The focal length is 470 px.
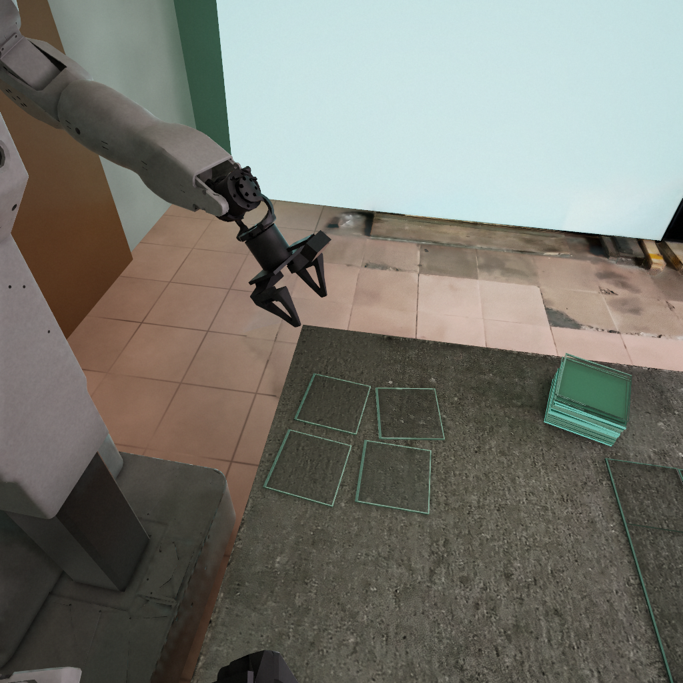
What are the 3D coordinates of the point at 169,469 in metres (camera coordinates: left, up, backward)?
(0.436, -0.324, -1.188)

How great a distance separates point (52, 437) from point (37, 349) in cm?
13.7

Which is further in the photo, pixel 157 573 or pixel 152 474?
pixel 152 474

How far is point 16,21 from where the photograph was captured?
709 mm

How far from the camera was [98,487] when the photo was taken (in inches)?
32.73

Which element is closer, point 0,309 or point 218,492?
point 0,309

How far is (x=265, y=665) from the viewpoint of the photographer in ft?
1.18

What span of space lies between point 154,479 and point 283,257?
2.425ft

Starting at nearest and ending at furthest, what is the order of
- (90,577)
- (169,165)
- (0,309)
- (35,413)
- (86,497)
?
(0,309)
(35,413)
(169,165)
(86,497)
(90,577)

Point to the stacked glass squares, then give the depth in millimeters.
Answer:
[600, 391], 711 millimeters

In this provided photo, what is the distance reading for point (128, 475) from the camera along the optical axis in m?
1.17

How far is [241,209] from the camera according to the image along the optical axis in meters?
0.70

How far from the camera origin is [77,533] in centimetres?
79.9

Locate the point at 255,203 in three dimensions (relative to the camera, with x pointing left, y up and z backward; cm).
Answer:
(13.2, 21.1, -71.4)

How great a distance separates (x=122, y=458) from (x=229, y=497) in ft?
0.97

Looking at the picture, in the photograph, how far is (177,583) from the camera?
39.11 inches

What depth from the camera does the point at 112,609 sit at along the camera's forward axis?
0.95 meters

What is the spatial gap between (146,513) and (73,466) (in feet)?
1.42
